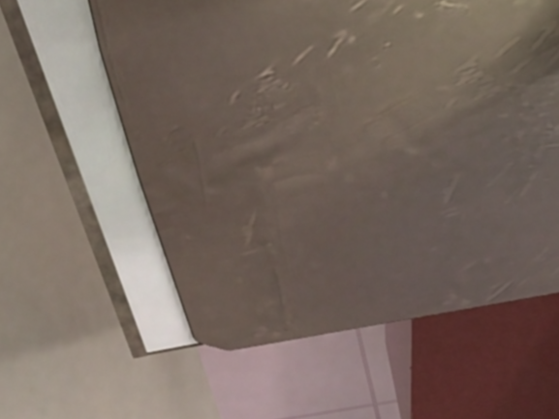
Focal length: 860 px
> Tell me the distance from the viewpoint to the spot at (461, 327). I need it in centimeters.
about 97.0 centimeters
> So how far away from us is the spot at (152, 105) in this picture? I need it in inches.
about 12.9 inches
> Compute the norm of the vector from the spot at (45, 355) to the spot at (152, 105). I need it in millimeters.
about 487 millimeters
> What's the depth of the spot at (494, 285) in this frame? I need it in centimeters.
about 36.7 centimeters
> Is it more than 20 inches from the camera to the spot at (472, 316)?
yes
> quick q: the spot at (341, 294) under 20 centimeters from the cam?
no
